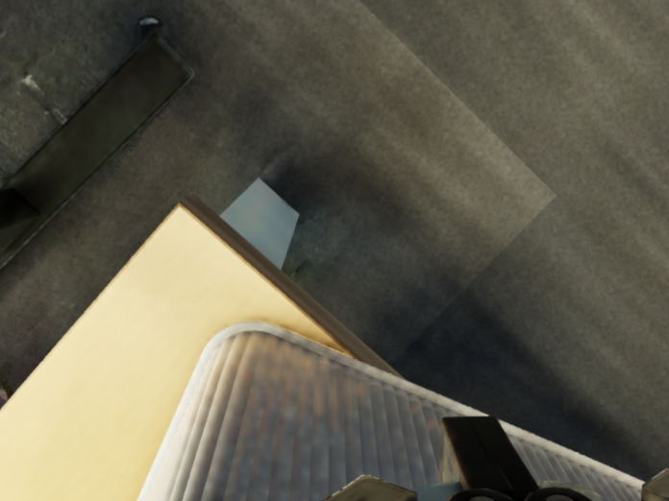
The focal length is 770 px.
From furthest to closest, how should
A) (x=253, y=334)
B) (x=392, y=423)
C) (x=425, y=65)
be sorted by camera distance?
(x=425, y=65) → (x=253, y=334) → (x=392, y=423)

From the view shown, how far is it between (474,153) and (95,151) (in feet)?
1.678

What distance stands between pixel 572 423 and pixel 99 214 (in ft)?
2.491

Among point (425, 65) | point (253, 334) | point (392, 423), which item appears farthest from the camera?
point (425, 65)

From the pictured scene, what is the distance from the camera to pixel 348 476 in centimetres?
25.5

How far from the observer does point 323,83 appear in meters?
1.054

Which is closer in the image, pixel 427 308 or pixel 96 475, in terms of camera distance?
pixel 96 475

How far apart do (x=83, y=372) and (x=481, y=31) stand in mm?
831

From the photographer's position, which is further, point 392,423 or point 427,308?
point 427,308

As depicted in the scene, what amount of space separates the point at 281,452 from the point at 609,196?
93.7cm

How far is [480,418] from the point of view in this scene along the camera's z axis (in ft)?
0.530

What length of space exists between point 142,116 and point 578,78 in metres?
0.586

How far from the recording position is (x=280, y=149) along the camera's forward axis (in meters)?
1.069

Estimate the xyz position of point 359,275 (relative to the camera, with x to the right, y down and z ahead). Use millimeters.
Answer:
(35, 37, 1101)

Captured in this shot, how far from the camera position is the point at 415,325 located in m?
1.115

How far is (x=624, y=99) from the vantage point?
41.70 inches

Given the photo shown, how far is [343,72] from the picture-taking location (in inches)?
41.40

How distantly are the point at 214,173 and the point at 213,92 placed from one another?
0.108 metres

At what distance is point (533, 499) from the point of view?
0.121 metres

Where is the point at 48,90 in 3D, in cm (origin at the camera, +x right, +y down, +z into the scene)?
(-38.5, -21.4, 105.4)

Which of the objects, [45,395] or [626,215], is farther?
[626,215]

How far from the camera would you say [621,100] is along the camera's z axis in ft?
3.475

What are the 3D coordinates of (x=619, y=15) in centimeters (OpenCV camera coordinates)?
(38.1, -31.3, 104.0)
